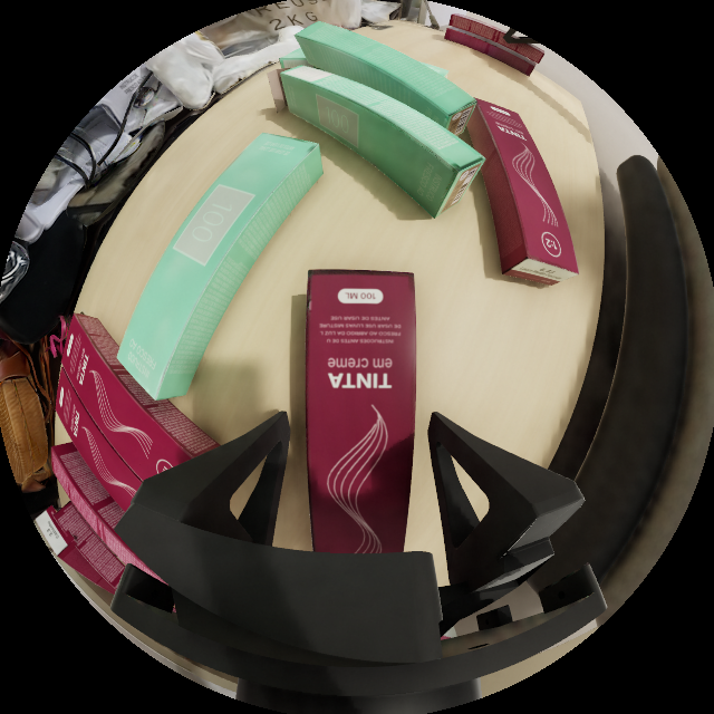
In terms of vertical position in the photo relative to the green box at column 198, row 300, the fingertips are further down.
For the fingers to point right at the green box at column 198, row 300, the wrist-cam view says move up.
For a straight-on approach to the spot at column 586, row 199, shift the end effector 9 inches right and 6 inches up.
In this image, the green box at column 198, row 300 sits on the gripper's left.
